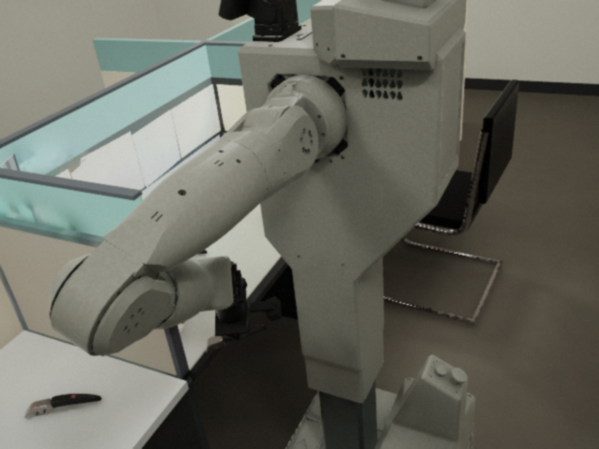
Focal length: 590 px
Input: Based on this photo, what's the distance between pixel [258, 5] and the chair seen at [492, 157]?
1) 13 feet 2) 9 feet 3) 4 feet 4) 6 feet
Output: 3
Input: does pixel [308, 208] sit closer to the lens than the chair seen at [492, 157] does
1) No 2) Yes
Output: 2
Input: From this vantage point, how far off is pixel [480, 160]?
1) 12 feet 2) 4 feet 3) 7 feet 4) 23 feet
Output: 3
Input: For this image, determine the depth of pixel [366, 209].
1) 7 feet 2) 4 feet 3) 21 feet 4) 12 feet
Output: 2
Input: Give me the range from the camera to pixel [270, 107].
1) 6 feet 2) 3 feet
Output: 2
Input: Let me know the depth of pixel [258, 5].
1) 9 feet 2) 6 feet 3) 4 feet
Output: 3
